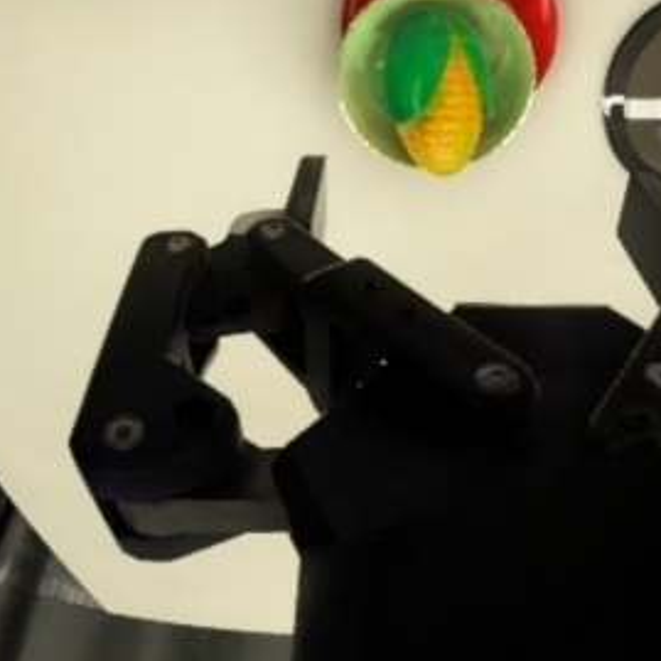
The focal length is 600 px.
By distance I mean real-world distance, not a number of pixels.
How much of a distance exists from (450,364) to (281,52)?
22.4 cm

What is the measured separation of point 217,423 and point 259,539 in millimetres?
509

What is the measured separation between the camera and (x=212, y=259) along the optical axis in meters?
0.119

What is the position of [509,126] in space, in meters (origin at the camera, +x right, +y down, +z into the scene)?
(0.076, -0.085, 0.234)

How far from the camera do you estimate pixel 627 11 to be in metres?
0.227

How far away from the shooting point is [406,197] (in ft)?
0.994

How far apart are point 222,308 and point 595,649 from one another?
3.75 inches

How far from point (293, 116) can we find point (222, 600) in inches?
23.22

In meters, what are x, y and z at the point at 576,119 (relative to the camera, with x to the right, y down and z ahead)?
(0.123, -0.102, 0.266)

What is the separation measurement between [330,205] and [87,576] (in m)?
0.608

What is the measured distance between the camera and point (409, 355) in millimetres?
84

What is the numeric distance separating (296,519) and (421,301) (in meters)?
0.039

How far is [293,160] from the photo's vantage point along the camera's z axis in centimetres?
29.4

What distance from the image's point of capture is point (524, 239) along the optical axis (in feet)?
1.031

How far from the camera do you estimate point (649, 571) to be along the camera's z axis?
0.038 meters

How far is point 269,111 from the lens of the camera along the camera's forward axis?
0.909 feet

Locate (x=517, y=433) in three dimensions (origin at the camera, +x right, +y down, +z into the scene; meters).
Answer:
(0.025, 0.015, 0.079)

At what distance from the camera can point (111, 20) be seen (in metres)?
0.250
